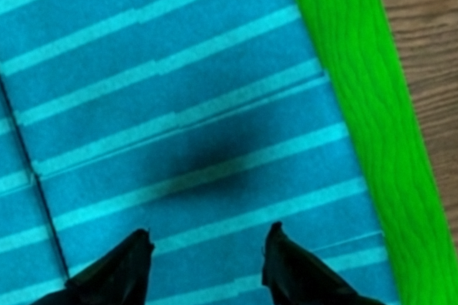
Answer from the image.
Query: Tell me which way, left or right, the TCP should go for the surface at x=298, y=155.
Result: right
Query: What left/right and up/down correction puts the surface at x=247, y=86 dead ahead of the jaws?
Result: 1.8 cm right, 4.0 cm up
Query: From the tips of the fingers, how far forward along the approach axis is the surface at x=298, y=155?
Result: 4.5 cm
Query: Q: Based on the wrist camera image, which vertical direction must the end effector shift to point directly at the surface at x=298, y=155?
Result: up
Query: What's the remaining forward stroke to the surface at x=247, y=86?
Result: 5.7 cm
